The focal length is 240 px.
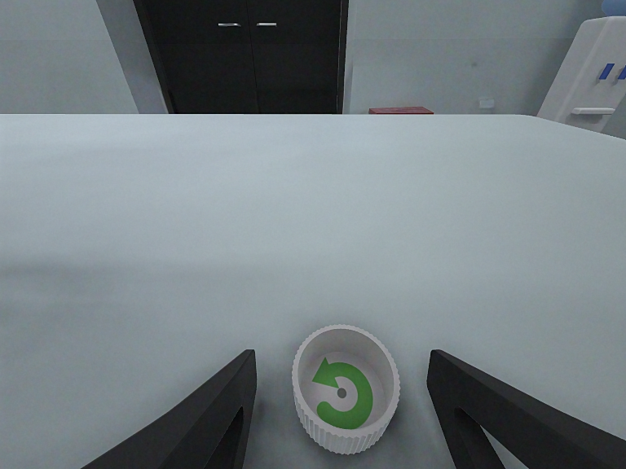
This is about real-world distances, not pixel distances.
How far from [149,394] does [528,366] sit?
0.137 meters

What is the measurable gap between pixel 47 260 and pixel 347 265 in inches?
6.76

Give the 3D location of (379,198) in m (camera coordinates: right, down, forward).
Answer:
(0.055, -0.030, 0.201)

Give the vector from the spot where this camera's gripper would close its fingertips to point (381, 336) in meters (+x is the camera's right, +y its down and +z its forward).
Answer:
(0.019, 0.000, 0.023)

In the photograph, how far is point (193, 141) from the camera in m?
0.348

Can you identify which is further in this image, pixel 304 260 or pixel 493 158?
pixel 493 158

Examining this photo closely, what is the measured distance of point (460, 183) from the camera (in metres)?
0.225

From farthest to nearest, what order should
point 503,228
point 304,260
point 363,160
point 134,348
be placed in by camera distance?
point 363,160, point 503,228, point 304,260, point 134,348

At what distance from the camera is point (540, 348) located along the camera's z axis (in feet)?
0.314

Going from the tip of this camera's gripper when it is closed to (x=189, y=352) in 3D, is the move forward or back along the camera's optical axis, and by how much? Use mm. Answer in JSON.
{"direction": "forward", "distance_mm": 17}

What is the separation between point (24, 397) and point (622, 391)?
0.671 ft

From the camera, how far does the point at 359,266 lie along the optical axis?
0.134m

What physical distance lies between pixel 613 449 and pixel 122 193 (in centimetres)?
28.0

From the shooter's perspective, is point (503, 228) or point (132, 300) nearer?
point (132, 300)

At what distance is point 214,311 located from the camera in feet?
0.362

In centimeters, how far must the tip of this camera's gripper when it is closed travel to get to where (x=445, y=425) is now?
3.1

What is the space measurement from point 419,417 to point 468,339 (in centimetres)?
4.0

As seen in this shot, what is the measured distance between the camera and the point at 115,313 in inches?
4.32

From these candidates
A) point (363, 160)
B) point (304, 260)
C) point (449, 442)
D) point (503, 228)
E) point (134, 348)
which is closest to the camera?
point (449, 442)

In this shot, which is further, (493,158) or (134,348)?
(493,158)

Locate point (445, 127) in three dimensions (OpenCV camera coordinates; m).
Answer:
(0.227, -0.184, 0.415)

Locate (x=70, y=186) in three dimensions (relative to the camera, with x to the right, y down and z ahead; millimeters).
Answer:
(-222, -44, 221)

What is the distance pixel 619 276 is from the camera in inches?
5.01

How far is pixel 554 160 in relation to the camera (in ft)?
0.902

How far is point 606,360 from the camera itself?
92 millimetres

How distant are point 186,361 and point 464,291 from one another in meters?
0.127

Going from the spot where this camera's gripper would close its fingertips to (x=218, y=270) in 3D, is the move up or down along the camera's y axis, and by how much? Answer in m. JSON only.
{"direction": "up", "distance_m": 0.022}
